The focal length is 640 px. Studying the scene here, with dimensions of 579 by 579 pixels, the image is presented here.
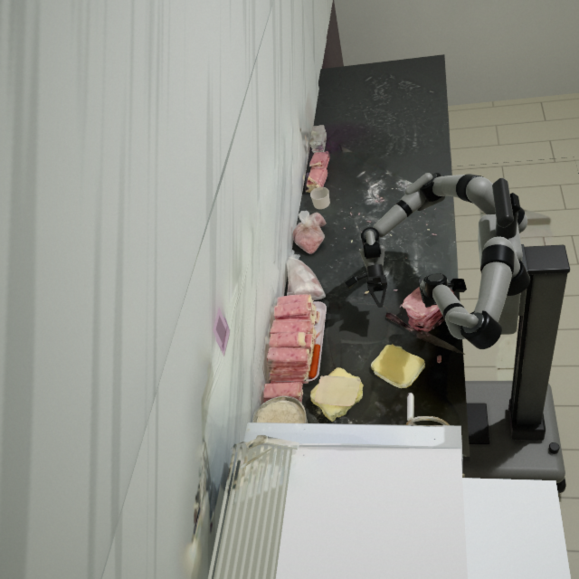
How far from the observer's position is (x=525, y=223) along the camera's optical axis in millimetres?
2056

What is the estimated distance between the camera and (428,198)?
7.385ft

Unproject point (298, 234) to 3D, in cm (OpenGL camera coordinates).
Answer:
(3.6, 22.6, -264.7)

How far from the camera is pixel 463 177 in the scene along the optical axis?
2.05 m

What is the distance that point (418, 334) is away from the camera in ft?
7.41

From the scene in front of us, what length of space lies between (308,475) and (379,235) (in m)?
1.00

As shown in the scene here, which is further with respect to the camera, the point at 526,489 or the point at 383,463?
the point at 526,489

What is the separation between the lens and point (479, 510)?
168.2 cm

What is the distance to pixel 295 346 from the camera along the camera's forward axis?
2177mm

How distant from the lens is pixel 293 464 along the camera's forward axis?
1.56 meters

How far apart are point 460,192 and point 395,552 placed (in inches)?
45.17

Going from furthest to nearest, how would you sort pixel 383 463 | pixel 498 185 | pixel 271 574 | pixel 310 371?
pixel 310 371 > pixel 498 185 > pixel 383 463 > pixel 271 574

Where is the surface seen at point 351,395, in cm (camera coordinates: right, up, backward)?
(20.4, -35.0, -211.3)

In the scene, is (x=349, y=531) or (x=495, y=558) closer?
(x=349, y=531)

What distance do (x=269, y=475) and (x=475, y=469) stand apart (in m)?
1.39

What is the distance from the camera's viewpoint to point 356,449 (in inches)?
61.27

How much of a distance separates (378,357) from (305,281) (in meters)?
0.43
